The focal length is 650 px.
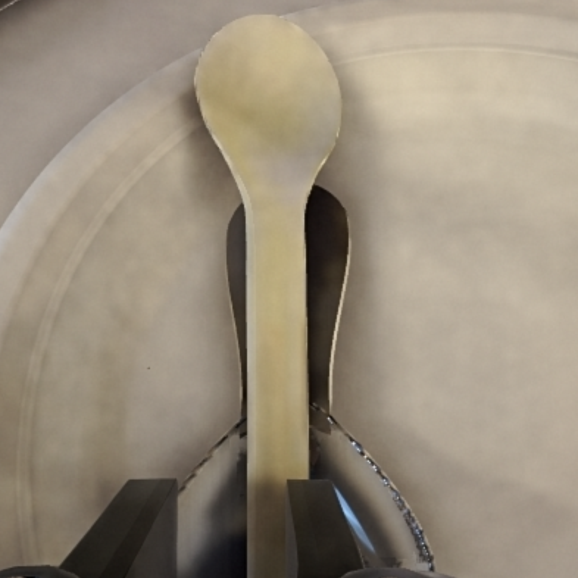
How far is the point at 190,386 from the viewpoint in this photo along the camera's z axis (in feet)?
0.468

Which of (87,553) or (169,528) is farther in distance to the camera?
(169,528)

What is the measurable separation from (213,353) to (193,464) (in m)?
0.025

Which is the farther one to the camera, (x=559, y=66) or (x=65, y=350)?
(x=559, y=66)

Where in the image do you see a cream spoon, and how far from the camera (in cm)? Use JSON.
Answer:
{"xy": [256, 88], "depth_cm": 16.5}

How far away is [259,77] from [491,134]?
0.213 feet

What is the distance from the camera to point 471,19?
0.173 metres

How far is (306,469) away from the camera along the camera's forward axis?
0.114 meters

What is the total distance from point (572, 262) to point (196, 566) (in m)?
0.110

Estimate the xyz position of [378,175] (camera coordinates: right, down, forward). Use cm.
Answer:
(2.3, -3.0, 17.3)

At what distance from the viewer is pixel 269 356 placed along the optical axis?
121mm

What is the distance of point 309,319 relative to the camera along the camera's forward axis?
0.452ft

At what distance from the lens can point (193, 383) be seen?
0.469 feet

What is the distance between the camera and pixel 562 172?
17.3 cm

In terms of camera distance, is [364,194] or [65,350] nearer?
[65,350]

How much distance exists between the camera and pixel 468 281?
0.157 meters

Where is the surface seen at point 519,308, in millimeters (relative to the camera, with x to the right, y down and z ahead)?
(53, 4, 153)
